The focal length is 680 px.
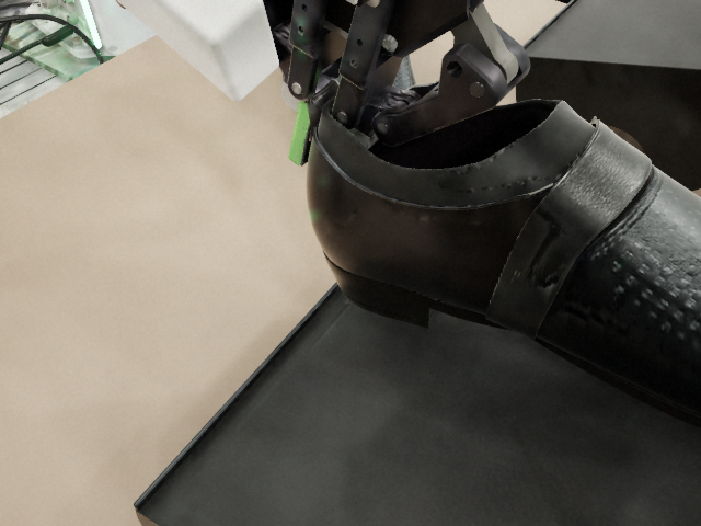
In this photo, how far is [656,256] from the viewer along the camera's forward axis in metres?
0.22

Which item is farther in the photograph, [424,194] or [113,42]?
[113,42]

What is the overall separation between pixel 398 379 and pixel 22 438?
8.45 inches

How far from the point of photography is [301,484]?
0.912ft

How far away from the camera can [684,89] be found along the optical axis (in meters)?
0.49

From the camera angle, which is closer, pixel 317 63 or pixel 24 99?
pixel 317 63

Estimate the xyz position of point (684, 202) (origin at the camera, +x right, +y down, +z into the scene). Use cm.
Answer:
(11.2, -2.0, 22.7)

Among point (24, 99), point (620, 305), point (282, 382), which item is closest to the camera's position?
point (620, 305)

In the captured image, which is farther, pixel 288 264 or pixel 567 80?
pixel 567 80

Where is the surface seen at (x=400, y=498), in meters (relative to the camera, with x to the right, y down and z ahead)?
(0.020, 0.092, 0.265)

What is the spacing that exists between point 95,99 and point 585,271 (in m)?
0.50

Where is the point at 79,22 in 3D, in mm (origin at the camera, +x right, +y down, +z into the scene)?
(-347, -307, 864)

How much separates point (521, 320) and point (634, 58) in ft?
1.15

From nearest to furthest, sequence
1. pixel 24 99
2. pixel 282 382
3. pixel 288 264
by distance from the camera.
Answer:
1. pixel 282 382
2. pixel 288 264
3. pixel 24 99

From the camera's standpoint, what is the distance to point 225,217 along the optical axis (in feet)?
1.64

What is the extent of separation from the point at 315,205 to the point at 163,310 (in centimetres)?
18.7

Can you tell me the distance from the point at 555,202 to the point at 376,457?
131mm

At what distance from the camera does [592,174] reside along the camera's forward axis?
218 millimetres

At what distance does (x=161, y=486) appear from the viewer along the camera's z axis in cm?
29.1

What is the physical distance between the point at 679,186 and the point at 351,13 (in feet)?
0.43

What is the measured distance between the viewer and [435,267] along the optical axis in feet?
0.86

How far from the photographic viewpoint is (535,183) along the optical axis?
0.22m

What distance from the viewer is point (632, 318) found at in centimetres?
22.4
